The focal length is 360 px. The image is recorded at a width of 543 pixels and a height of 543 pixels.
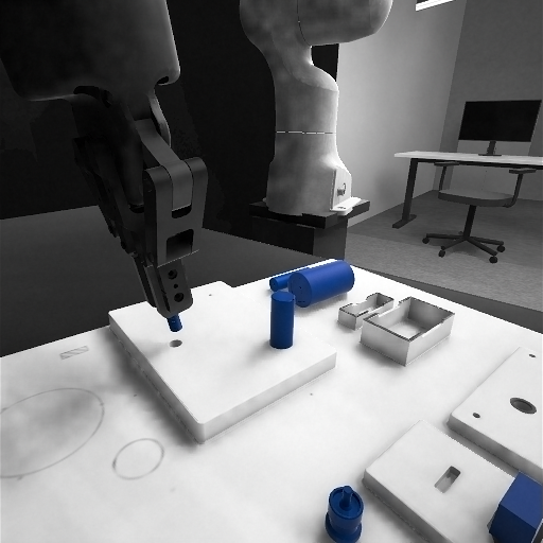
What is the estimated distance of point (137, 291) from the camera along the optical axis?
0.369 meters

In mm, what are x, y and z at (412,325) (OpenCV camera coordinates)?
(119, 45, 301)

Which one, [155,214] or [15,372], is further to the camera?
[15,372]

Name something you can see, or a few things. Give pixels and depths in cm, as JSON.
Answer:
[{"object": "large blue cylinder", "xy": [335, 279], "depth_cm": 32.8}, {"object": "small blue stepped cylinder", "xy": [339, 509], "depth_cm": 14.0}, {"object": "blue short cylinder", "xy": [281, 337], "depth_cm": 23.8}]

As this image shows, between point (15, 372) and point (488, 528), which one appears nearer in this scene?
point (488, 528)

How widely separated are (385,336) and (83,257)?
39.0 centimetres

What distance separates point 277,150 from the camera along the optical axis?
0.648 metres

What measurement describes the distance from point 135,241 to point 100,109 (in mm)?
66

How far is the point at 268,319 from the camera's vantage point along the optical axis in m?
0.278

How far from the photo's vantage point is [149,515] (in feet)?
0.491

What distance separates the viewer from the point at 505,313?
33.8cm

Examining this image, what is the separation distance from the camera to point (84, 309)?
331 millimetres

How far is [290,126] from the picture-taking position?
24.04 inches

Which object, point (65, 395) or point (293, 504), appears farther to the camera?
point (65, 395)

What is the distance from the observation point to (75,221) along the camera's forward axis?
2.081 feet

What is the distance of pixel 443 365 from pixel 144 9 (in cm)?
26.5

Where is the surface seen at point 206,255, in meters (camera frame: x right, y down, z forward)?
(-0.087, -0.022, 0.478)

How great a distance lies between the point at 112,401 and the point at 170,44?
19.3 cm
